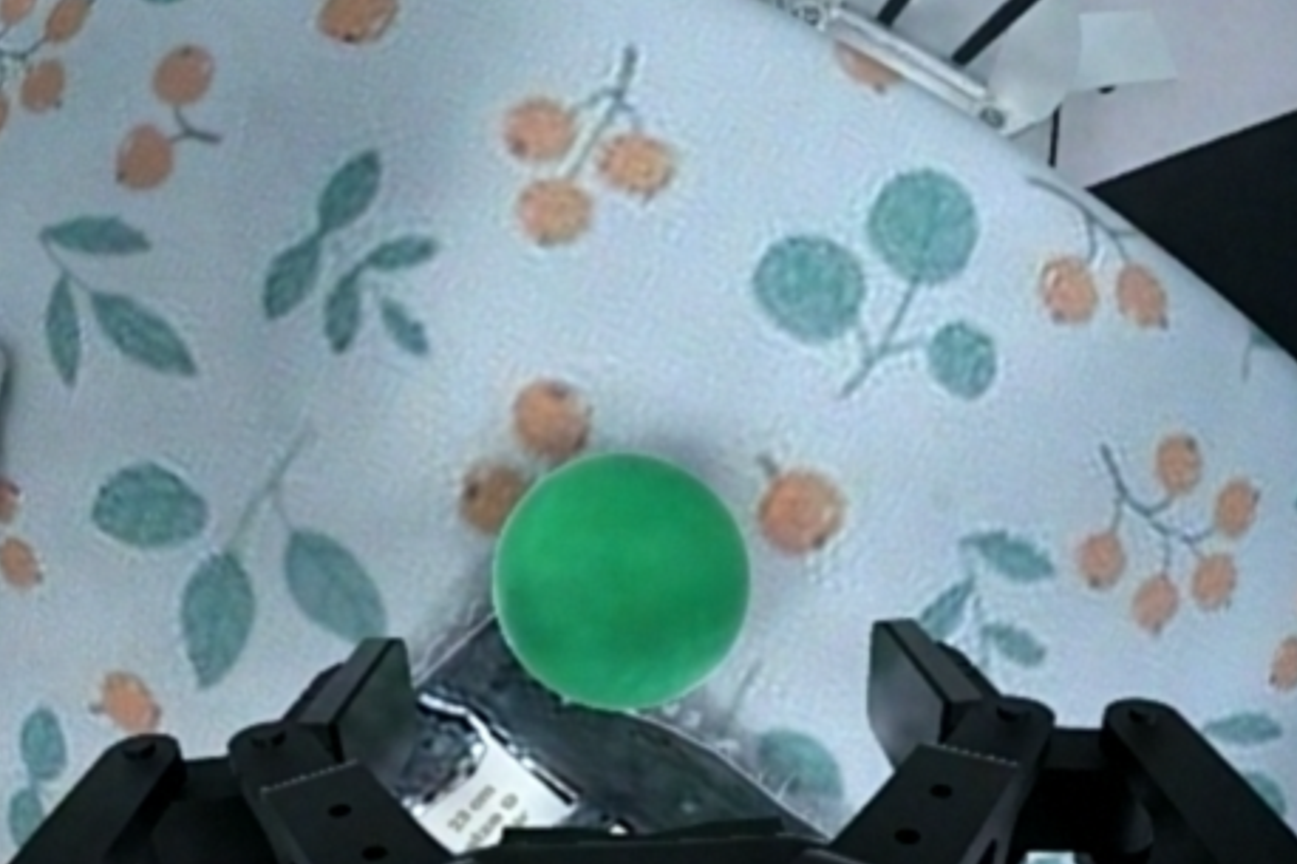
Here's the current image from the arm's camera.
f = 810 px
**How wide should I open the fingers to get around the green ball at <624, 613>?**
approx. 0.058 metres

